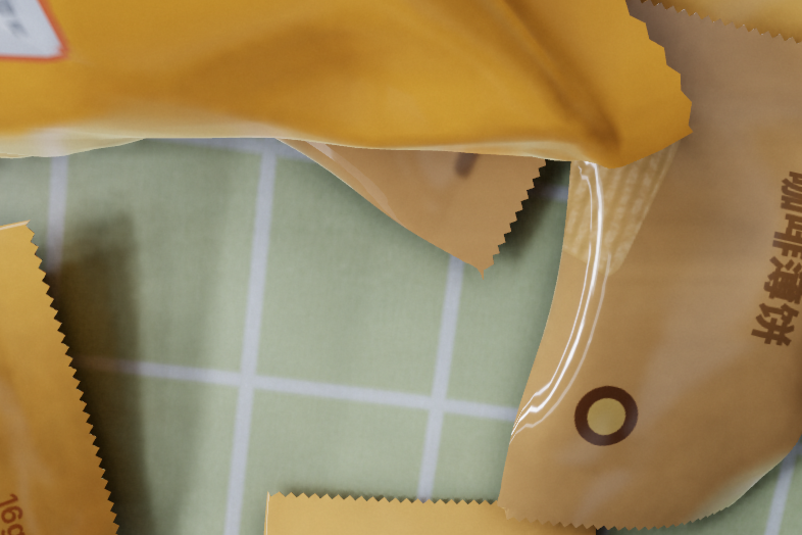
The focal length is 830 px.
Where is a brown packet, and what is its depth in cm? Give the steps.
Location: (682, 324)
Edge pixels: (625, 526), (769, 33)
Span in pixels = sqrt((769 - 625)^2 + (526 - 33)^2) = 514 px
True span: about 10.0 cm
Distance = focal length * true span / span in pixels = 830 * 10.0 / 514 = 16.1 cm
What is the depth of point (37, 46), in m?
0.078
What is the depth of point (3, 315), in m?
0.151
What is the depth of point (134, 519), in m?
0.175
